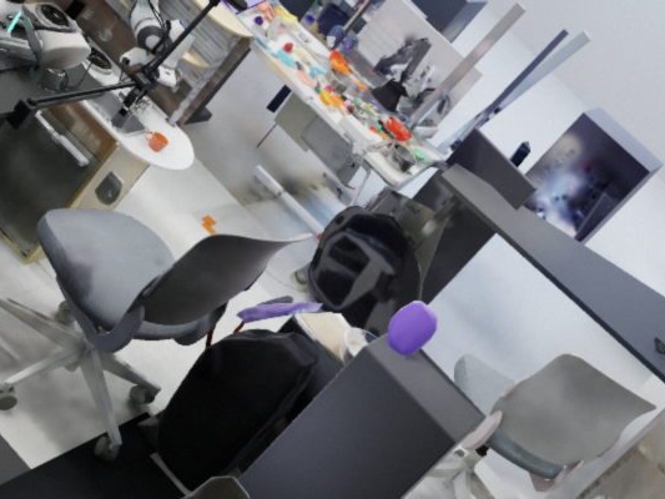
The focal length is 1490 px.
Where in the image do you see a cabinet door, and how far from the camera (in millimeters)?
[35, 185], 4783 millimeters

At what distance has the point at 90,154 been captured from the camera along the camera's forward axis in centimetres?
468.7

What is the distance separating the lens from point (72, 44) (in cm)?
418.4

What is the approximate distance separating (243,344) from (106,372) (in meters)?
0.574

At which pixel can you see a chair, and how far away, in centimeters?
(557, 399), 502.9 centimeters

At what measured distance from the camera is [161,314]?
4.155 metres

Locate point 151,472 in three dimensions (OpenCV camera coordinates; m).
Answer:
(-0.542, 0.668, 4.486)

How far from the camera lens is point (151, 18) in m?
4.548

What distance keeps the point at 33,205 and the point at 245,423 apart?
104.8cm

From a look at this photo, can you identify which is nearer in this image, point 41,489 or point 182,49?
point 41,489

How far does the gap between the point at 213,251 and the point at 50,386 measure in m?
0.814

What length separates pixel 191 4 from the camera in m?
4.854

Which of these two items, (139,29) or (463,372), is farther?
(463,372)

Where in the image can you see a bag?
(203, 445)

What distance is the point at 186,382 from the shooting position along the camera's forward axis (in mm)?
4451

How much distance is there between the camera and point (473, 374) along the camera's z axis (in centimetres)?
535.9

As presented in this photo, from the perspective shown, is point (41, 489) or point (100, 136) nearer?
point (41, 489)

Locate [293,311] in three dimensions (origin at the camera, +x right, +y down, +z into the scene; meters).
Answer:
(-0.114, 0.182, 4.404)

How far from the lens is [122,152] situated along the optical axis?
15.506ft

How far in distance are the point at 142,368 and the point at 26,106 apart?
1.154 metres
